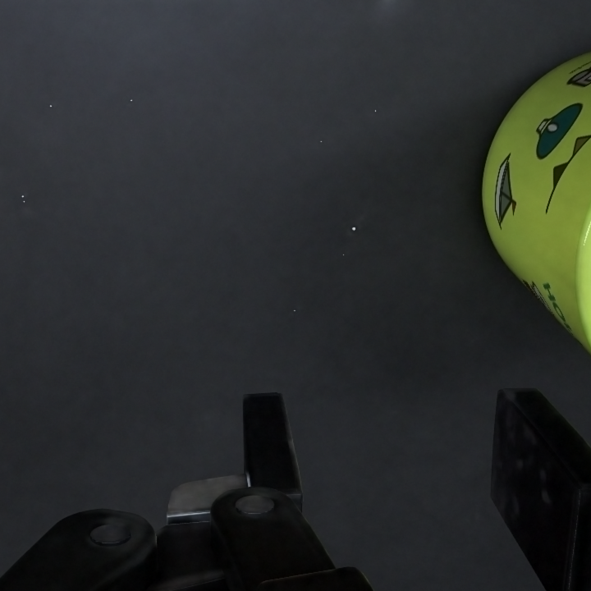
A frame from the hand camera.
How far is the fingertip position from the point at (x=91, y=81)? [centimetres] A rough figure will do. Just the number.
18

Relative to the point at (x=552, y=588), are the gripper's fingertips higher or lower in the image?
higher

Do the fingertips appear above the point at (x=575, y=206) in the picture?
no

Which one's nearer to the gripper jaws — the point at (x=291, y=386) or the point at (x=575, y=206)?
point at (x=575, y=206)

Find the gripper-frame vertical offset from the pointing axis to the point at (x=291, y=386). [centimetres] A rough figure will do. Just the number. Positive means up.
-5

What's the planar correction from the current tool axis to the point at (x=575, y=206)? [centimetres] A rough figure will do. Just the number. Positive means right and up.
5, 3

